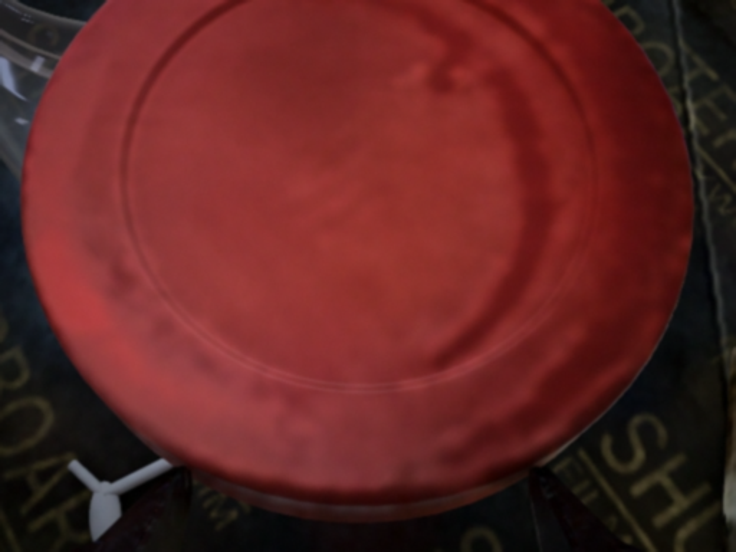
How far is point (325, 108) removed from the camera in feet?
0.550

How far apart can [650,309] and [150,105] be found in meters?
0.101

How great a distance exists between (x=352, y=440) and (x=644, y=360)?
0.174ft

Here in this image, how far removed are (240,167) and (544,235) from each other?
58mm

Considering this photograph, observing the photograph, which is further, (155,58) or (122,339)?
(155,58)

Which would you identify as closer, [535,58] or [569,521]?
[569,521]

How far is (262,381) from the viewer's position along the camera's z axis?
14.6 cm

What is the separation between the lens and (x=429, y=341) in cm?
15.1

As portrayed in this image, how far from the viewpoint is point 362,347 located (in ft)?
0.492

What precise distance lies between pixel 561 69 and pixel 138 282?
9.2cm

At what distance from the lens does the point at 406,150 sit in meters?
0.165

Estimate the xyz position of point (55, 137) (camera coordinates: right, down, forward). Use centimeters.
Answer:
(-5.9, -2.6, 16.2)

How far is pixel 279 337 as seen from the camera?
0.493 feet

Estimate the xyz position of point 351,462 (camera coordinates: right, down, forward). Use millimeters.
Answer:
(-3, 30, 141)

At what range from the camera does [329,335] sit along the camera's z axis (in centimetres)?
15.1

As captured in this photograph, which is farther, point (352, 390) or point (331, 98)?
point (331, 98)

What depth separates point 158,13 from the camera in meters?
0.173
